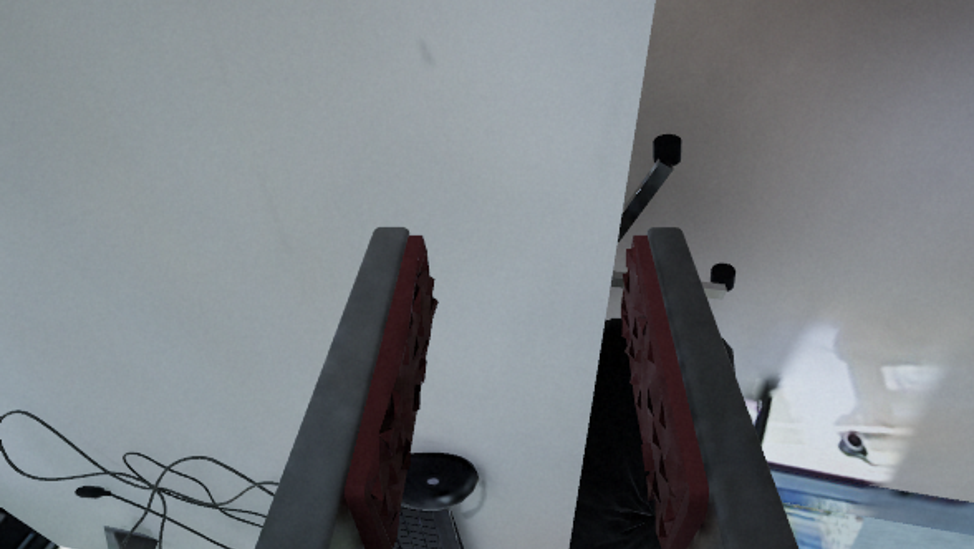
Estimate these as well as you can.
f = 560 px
Do I correct left or right to get aligned with the spot at 416,483?
=> left
whats the distance gripper tips -> the spot at 411,485
Round it.
=> 44 cm
Quick one: lateral offset from the jaws to the spot at 436,486? Round it.
=> left 8 cm
